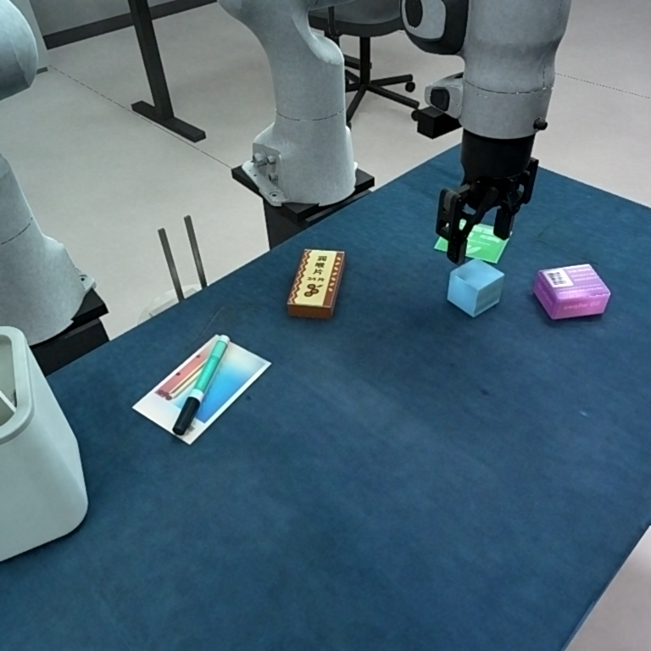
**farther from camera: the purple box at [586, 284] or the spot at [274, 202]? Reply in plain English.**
The spot at [274, 202] is the farther one.

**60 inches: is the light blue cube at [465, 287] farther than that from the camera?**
No.

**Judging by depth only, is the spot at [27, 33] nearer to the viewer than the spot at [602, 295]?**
Yes.

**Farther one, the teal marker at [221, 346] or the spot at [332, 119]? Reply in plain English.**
The spot at [332, 119] is farther.

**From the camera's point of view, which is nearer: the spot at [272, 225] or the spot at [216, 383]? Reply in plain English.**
Closer: the spot at [216, 383]

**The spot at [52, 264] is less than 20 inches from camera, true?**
No.

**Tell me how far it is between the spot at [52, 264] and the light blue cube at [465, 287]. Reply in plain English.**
Close to 21.0 inches.

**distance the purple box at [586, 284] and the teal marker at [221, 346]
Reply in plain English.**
It comes to 18.6 inches.

